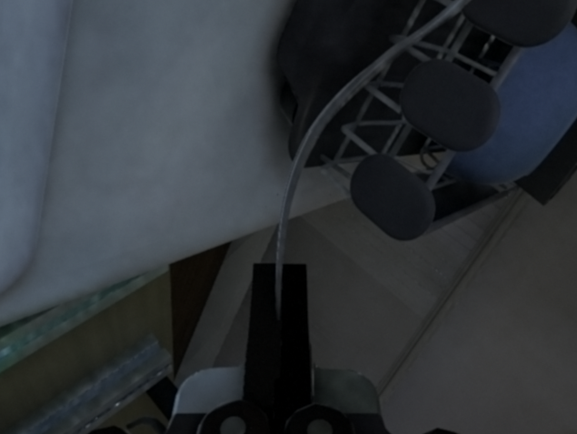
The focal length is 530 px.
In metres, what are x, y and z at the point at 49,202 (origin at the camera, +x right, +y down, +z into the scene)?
(-0.123, -0.008, 0.271)

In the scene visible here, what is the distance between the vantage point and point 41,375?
20.03 inches

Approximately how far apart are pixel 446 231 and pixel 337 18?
5.175ft

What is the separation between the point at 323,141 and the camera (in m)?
0.394

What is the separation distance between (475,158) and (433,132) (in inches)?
7.15

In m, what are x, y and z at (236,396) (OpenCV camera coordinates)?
(-0.009, 0.032, 0.096)

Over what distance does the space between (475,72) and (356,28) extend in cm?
25.8

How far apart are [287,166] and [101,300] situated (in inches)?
7.41

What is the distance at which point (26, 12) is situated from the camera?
0.605 ft

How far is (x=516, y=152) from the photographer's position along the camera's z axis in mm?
429

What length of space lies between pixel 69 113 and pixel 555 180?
487 millimetres

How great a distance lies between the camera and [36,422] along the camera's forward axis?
0.531m

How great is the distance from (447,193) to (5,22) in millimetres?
395

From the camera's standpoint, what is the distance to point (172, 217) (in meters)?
0.359

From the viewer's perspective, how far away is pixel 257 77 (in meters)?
0.330

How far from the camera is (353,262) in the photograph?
2067mm

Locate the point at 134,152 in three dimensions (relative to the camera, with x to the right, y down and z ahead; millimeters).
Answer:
(-86, -36, 293)

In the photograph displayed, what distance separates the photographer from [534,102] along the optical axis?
1.336ft
